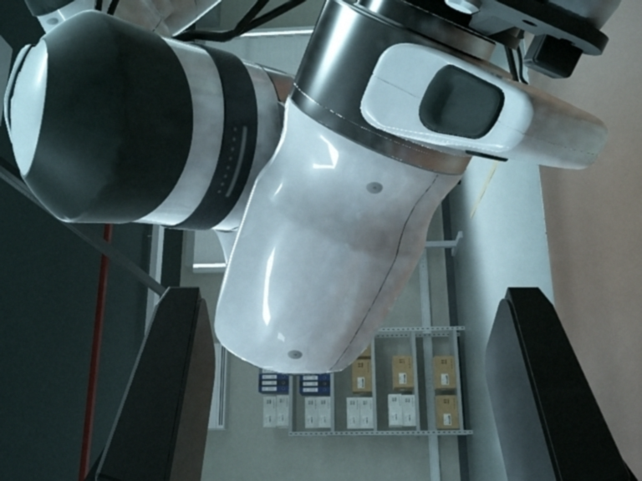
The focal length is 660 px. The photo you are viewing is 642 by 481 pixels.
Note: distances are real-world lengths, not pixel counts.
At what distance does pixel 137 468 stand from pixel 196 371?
0.021m

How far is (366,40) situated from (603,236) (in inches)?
20.45

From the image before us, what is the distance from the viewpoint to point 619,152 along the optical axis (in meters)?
0.634

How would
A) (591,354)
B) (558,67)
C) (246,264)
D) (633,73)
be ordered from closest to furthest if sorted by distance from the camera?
(558,67), (246,264), (633,73), (591,354)

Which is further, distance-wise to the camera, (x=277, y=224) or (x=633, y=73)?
(x=633, y=73)

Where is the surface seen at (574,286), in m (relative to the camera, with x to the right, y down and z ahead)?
(0.303, 0.054, 0.782)

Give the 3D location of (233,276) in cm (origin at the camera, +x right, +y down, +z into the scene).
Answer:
(-4.1, 1.7, 31.0)

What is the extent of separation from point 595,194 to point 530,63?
0.536m

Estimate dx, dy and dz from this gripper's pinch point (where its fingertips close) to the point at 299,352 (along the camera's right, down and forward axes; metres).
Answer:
(-0.015, 0.038, 0.177)

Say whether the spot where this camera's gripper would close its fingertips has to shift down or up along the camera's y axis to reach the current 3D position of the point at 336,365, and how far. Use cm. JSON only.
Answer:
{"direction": "down", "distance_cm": 4.6}

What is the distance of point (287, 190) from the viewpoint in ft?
0.932

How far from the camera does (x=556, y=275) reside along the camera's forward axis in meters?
0.855

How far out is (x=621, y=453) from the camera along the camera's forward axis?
2.138ft

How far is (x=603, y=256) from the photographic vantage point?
2.245 feet

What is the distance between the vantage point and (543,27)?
7.99 inches

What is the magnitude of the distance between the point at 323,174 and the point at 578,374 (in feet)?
0.603

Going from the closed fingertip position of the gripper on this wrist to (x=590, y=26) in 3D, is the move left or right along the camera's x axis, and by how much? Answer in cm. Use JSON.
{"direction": "right", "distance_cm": 7.5}

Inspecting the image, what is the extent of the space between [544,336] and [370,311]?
0.195 meters

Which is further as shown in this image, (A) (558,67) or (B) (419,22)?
(B) (419,22)

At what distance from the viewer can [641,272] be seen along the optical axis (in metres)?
0.593

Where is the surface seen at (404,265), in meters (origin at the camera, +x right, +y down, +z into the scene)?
(0.037, 0.011, 0.295)

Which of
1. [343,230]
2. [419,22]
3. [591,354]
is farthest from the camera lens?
[591,354]

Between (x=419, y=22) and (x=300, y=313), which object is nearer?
(x=419, y=22)

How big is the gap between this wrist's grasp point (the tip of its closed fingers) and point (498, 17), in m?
0.137

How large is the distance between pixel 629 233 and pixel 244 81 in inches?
17.55

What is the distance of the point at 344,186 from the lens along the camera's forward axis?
10.71 inches

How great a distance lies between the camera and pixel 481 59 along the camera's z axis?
0.884ft
